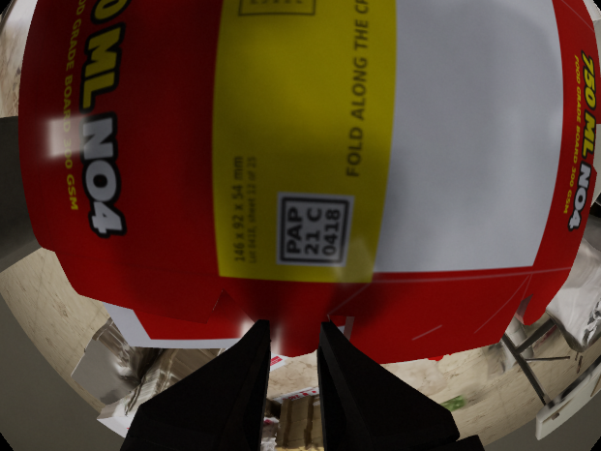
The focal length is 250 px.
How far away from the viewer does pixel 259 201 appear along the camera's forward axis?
78 mm

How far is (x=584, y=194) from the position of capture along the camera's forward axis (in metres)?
0.07

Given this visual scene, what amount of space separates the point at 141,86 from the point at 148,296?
8.3cm

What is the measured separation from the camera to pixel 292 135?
0.234ft

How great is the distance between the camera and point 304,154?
73 mm

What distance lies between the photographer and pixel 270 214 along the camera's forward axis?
0.08 meters

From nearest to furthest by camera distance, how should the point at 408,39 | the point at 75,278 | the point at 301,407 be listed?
1. the point at 408,39
2. the point at 75,278
3. the point at 301,407

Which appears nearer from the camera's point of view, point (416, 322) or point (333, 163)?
point (333, 163)

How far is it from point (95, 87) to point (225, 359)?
10.5 cm

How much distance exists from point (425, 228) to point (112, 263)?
12.6cm

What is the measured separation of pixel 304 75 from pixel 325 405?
0.371ft

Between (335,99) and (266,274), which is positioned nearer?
(335,99)

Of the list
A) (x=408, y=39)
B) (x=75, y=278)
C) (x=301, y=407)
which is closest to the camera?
(x=408, y=39)

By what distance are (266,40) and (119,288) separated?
115 mm

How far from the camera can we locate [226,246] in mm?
84

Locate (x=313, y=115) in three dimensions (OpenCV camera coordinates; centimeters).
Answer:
(0.4, -3.2, 6.9)

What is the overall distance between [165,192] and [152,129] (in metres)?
0.02

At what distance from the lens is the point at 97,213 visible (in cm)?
8.0

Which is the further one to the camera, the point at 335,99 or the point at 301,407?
the point at 301,407

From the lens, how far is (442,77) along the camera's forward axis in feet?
0.21

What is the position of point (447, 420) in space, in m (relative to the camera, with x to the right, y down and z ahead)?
(0.029, 0.039, 0.034)

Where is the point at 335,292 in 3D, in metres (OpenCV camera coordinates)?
(0.013, 0.025, 0.090)

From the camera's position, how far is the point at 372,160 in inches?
2.90
